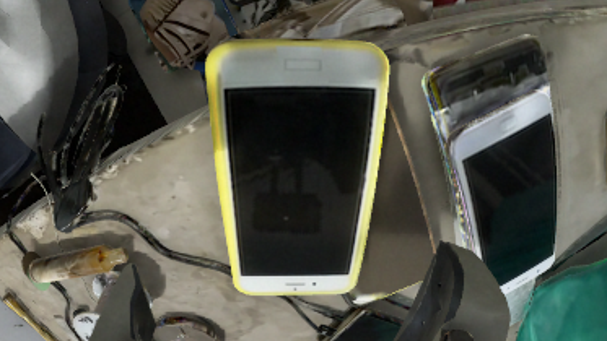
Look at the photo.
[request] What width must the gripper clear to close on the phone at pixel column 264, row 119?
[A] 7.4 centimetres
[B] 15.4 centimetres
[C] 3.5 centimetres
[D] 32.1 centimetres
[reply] [A] 7.4 centimetres
